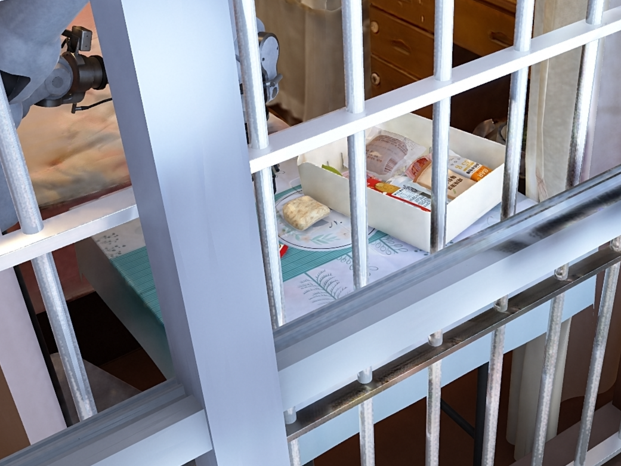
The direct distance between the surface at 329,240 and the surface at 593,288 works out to 0.46 metres.
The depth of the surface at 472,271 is 1.00 metres.
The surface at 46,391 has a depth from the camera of 1.01 metres.
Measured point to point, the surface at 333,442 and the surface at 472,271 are 0.44 metres apart.
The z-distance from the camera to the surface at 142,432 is 0.84 metres.
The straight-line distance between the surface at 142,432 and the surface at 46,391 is 0.22 metres.
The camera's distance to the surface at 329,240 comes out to 1.52 metres.
